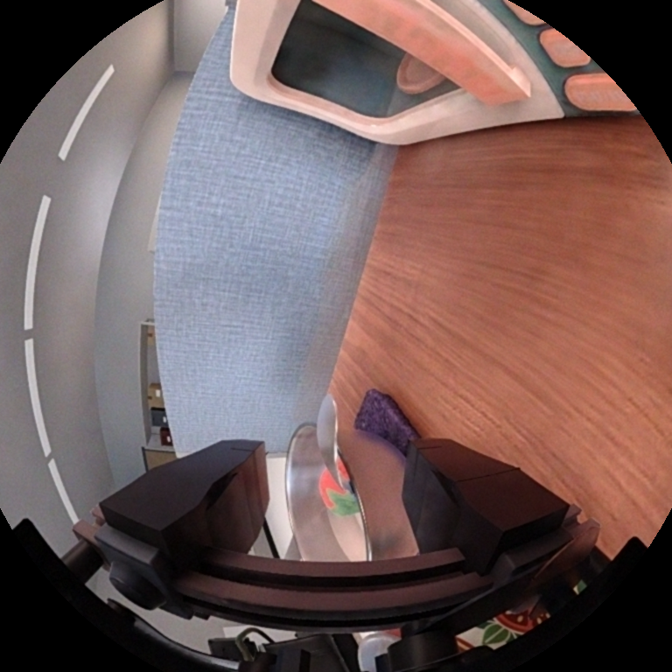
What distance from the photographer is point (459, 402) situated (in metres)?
0.125

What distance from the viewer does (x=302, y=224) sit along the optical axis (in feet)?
0.806

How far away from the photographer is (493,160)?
0.105m

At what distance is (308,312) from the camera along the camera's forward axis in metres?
0.314

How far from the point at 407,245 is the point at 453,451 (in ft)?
0.507

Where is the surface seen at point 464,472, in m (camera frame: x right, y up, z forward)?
(0.024, -0.026, 0.041)

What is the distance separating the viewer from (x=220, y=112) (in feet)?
0.498

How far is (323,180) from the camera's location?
22.3 centimetres

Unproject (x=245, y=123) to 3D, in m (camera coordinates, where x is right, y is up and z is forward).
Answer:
(-0.080, 0.188, 0.167)

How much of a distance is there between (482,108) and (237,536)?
0.645ft

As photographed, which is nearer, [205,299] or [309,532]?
[309,532]

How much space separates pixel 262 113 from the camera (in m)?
0.165

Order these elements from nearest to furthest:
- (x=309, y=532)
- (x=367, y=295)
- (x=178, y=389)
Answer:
(x=309, y=532), (x=367, y=295), (x=178, y=389)

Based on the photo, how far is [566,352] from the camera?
0.076 m

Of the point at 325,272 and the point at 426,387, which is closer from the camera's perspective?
the point at 426,387

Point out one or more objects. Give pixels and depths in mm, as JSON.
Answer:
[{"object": "spoon", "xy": [325, 437], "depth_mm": 85}]

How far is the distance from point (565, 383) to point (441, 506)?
0.270 feet

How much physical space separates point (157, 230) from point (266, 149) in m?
0.129
